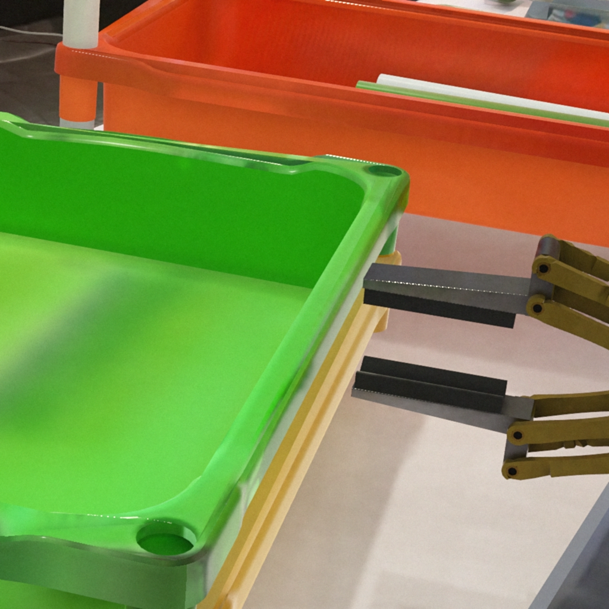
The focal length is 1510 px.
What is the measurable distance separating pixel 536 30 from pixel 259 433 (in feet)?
2.21

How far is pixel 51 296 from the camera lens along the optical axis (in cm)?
85.1

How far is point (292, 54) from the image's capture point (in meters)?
1.21

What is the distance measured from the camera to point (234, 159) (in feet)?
2.91

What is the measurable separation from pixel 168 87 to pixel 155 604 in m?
0.52

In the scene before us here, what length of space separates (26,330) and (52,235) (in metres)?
0.13

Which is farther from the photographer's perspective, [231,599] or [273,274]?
[273,274]

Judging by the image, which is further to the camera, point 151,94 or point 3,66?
point 3,66

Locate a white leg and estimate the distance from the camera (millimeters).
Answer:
[85,35], 950 millimeters

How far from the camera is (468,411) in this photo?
26.62 inches

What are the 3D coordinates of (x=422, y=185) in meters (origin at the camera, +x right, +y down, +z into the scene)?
(0.074, -0.075, 0.949)

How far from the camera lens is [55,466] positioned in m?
0.68

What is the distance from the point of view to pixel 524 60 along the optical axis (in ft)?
3.84

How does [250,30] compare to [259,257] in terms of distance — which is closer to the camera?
[259,257]

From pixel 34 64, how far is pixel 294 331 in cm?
165.3

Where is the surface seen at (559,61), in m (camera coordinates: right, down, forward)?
(0.196, -0.187, 1.164)

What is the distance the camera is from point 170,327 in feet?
2.72

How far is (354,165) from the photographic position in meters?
0.88
